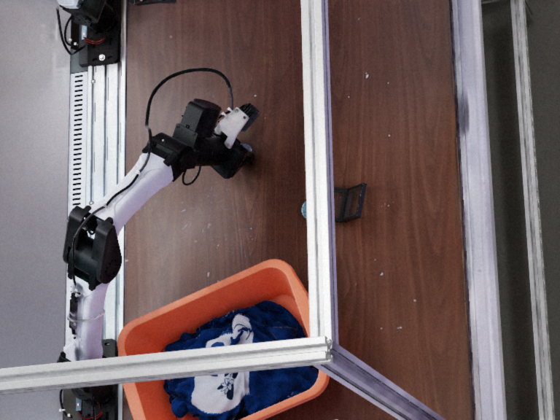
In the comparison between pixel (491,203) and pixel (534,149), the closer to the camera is pixel (491,203).
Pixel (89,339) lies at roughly 10.2 ft from the camera.
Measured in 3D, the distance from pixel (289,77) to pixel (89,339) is 2.2 ft.
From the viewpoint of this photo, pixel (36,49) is 11.7 ft away.
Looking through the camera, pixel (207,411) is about 10.3 ft away.
